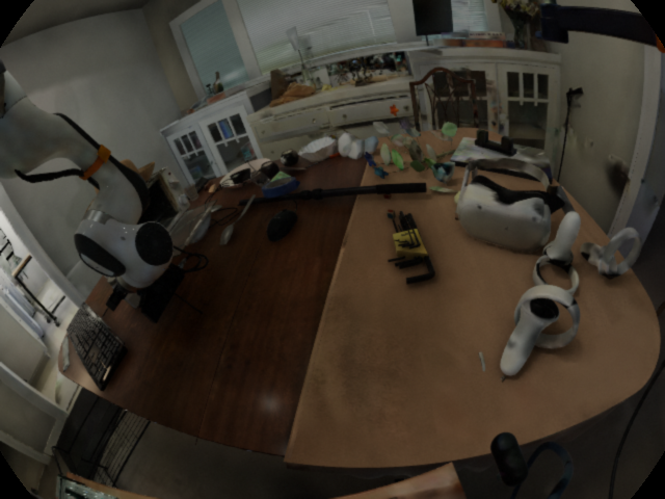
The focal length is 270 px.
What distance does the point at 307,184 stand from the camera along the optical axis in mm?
806

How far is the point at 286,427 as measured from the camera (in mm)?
297

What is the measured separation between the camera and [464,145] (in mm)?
728

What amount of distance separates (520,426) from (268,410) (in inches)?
13.04

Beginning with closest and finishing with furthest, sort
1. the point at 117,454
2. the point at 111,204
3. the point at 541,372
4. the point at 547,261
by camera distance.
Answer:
the point at 541,372, the point at 111,204, the point at 547,261, the point at 117,454

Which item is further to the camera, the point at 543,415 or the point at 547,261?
the point at 547,261

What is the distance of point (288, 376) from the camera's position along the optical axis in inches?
14.06

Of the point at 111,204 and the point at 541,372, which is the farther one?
the point at 111,204

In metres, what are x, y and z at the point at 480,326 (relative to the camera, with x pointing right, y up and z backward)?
(0.213, -0.111, -0.334)

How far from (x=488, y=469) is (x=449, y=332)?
2.792ft

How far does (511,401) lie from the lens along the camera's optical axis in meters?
0.241

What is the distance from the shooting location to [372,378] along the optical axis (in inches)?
12.81

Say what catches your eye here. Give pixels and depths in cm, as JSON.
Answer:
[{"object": "side chair", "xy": [433, 111], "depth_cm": 133.9}, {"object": "vr headset", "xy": [477, 213], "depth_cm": 41.6}, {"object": "white vr controller", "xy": [540, 312], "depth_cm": 25.1}, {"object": "black keyboard", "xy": [86, 341], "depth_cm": 49.1}, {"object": "black computer mouse", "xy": [280, 229], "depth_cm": 61.0}]

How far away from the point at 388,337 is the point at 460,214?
258mm

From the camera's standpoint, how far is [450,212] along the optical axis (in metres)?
0.537

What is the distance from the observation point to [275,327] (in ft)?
1.413

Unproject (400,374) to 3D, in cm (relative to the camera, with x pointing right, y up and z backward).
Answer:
(9.0, -16.5, -31.9)

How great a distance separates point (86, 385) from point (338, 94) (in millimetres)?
2001
